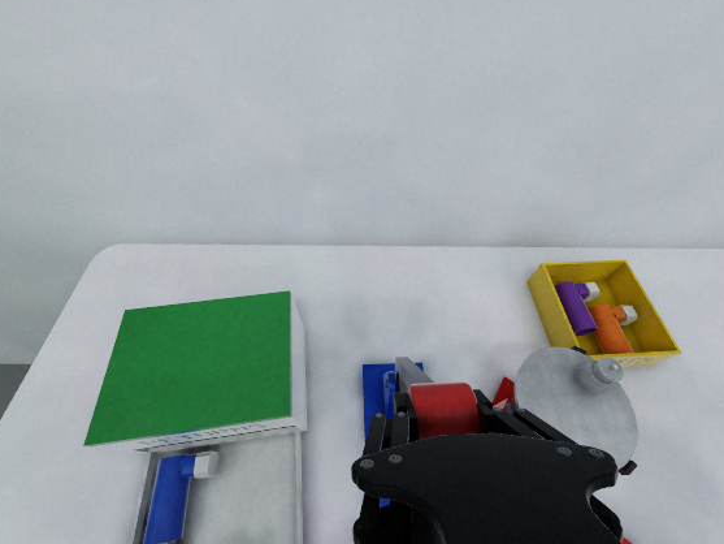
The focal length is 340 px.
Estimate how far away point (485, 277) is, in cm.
51.0
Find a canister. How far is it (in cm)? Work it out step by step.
Location: (606, 374)
Edges: (579, 384), (619, 364)
Size in the image = √((619 − 579)² + (384 − 364)²) = 45 px
Actual size ≈ 4.0 cm
Distance from the camera = focal length × actual size / size in the image = 340 × 4.0 / 45 = 30.2 cm
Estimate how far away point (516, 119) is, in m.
0.361
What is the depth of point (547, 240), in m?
0.542
